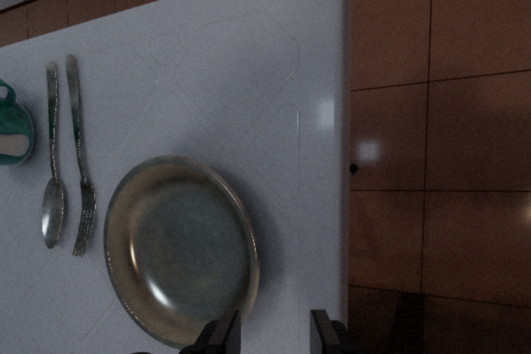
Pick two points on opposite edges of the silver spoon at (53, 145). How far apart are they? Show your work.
True span ≈ 20.7 cm
Opposite edges: (53, 61), (53, 247)
Apparent span = 247 - 61 = 186 px
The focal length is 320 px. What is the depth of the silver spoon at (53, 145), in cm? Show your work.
Depth = focal length * true span / apparent span = 320 * 20.7 / 186 = 35.6 cm
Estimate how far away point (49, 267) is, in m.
0.397
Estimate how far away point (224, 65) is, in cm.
27.4
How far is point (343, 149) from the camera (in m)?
0.244
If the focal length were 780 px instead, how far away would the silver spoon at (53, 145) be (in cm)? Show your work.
Depth = focal length * true span / apparent span = 780 * 20.7 / 186 = 86.8 cm
